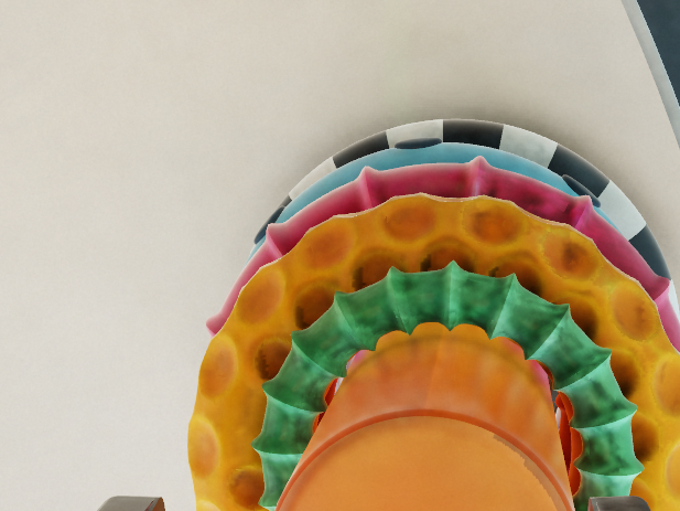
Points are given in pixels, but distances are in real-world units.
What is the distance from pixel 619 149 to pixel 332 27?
0.249 ft

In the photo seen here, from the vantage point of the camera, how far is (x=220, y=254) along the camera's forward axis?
39.2 cm

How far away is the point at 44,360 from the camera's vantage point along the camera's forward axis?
1.309 feet

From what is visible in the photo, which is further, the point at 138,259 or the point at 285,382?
the point at 138,259

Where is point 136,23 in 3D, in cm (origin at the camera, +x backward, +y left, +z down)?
(-38.8, 5.0, -5.6)

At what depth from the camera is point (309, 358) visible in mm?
256

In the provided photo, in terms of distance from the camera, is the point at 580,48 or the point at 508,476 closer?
the point at 508,476

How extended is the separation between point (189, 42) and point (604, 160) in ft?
0.345

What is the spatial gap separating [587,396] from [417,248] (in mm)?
37

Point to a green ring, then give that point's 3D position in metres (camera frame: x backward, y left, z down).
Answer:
[482,305], at (-0.253, -0.023, 0.008)

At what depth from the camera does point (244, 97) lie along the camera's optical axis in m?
0.387

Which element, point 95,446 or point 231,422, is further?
point 95,446

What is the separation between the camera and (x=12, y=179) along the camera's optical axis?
39.5 centimetres

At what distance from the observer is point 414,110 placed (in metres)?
0.384

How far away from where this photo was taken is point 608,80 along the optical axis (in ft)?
1.242

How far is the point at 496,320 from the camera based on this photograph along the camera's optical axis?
0.251 m

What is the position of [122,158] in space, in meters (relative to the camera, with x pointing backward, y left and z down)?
(-0.392, 0.053, -0.024)

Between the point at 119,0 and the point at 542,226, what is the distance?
6.38 inches
